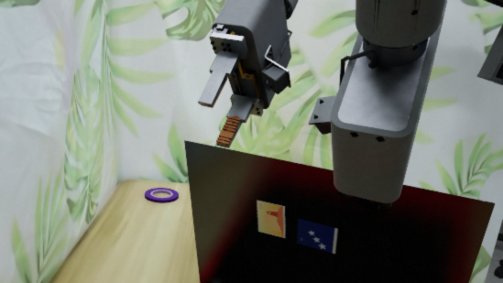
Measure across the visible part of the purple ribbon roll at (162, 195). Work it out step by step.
Real span: about 6.8 cm
Edges: (144, 195), (178, 195)
Apparent span = 178 - 144 = 34 px
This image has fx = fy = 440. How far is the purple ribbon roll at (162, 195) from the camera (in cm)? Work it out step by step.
Depth = focal length * real span / apparent span = 440 * 6.8 / 34 = 88.0 cm
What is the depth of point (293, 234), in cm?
45.9
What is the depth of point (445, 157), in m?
1.020
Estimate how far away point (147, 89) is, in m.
0.966
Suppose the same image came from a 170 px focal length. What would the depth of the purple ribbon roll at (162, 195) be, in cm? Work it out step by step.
Depth = focal length * real span / apparent span = 170 * 6.8 / 34 = 34.0 cm
